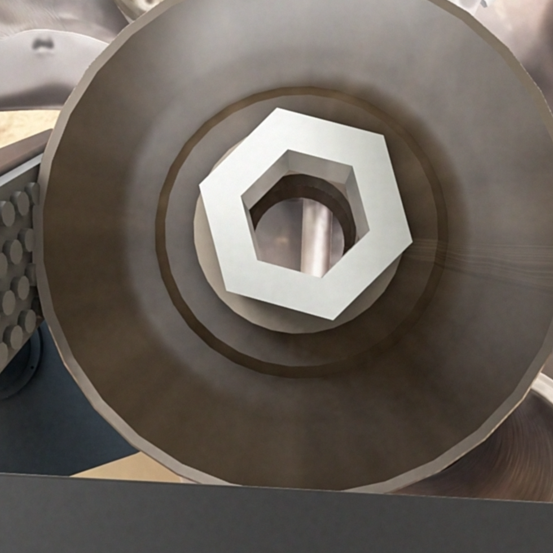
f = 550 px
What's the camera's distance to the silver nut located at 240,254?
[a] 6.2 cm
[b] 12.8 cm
a
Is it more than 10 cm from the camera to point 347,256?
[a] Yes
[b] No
b
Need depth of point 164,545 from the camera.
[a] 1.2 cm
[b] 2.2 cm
b
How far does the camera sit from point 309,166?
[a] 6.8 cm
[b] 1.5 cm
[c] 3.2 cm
a
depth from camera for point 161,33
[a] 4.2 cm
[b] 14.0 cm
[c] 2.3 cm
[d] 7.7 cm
d
